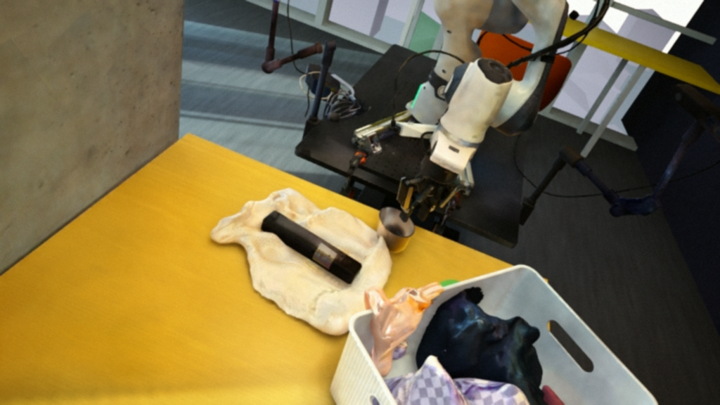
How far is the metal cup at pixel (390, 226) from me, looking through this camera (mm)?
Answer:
1067 millimetres
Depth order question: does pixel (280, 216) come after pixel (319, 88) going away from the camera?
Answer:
nope
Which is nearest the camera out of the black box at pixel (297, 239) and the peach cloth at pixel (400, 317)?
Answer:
the peach cloth
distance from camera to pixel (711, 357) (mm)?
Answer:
2171 millimetres
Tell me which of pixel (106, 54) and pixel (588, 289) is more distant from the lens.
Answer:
pixel (588, 289)
